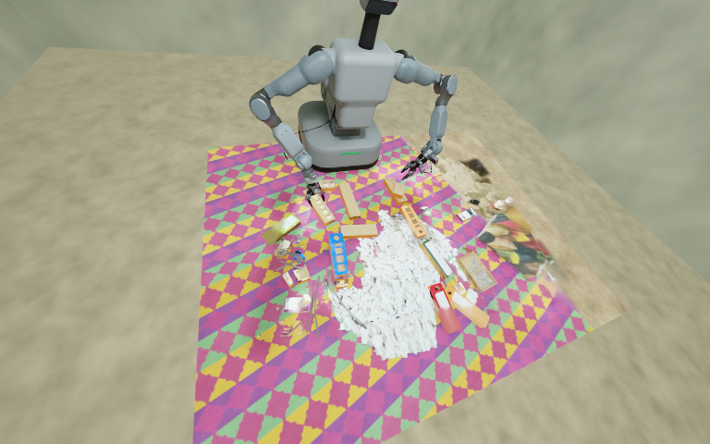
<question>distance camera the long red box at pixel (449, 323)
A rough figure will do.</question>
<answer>Looking through the camera, the long red box at pixel (449, 323) is about 1.1 metres away.</answer>
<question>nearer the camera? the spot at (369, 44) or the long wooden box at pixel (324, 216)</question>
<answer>Between the spot at (369, 44) and the long wooden box at pixel (324, 216), the lens is nearest to the spot at (369, 44).</answer>
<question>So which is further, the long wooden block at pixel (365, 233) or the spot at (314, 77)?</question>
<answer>Of the two, the long wooden block at pixel (365, 233) and the spot at (314, 77), the farther is the long wooden block at pixel (365, 233).</answer>
